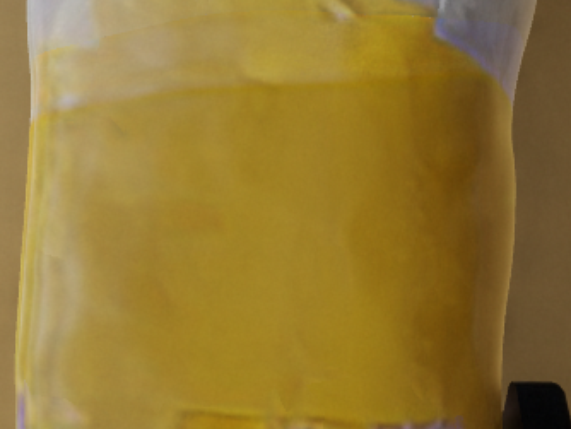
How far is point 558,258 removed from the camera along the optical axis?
19.6 centimetres

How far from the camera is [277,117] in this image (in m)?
0.114

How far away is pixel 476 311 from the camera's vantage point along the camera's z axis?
11.7 cm

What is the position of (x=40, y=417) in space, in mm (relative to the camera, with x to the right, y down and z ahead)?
(-29, 24, 114)

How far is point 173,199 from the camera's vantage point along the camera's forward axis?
11.4 cm

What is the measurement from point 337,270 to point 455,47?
0.032 meters

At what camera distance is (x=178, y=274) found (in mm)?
113

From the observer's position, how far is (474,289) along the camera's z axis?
0.385 feet

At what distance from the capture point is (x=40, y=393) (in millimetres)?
115

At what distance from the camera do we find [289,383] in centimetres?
10.9

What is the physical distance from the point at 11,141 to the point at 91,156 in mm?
94

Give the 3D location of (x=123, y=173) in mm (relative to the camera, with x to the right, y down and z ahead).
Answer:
(-19, -5, 116)

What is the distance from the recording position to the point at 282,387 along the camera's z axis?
109 millimetres

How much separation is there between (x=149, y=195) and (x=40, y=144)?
0.057ft

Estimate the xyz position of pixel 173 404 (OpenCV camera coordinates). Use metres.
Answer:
(-0.013, 0.022, 0.110)

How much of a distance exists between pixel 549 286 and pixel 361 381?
0.323 feet
